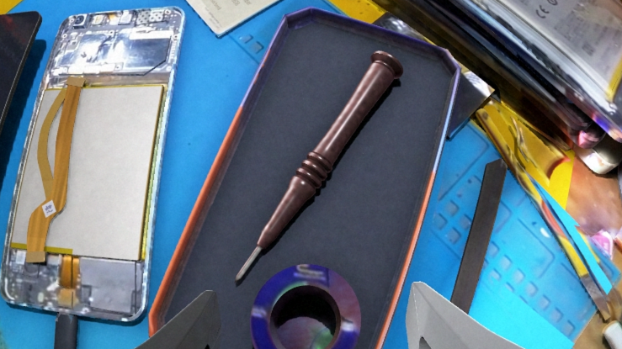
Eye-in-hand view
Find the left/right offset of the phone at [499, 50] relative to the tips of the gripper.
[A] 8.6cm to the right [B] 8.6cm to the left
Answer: A
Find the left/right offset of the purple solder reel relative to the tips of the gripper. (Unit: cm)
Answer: 0.3cm to the left
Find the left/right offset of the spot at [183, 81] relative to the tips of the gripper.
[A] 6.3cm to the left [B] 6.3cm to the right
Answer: A
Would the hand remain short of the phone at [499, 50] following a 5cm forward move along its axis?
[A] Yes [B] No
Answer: A
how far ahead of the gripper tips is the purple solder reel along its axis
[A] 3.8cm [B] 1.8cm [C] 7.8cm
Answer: A
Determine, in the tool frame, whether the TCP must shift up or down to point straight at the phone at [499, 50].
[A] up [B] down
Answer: A
